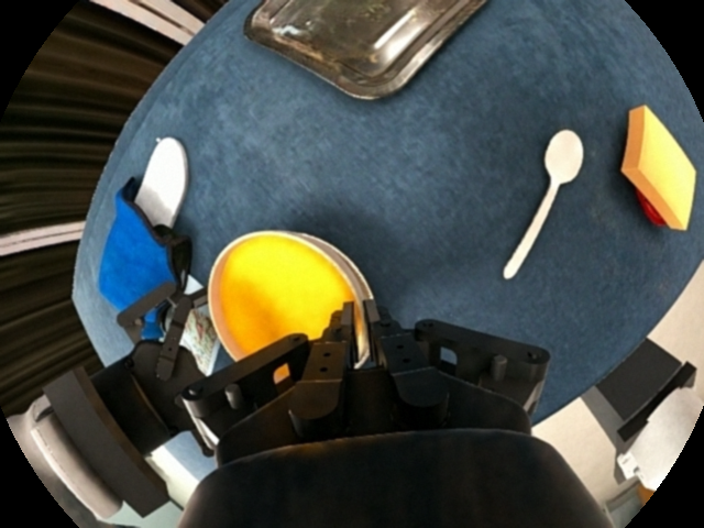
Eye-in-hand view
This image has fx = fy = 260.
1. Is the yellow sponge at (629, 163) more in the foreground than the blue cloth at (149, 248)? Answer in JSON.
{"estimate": true}
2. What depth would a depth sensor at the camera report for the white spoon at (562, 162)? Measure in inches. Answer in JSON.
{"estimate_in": 6}
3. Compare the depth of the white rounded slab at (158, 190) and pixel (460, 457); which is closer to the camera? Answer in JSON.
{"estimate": "pixel (460, 457)"}
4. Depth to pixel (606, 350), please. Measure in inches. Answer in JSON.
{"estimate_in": 7}
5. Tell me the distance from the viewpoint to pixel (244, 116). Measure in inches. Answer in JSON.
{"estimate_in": 8}
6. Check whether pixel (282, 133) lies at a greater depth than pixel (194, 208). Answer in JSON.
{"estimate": false}
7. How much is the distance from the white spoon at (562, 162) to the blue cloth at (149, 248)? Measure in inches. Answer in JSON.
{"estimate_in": 15}
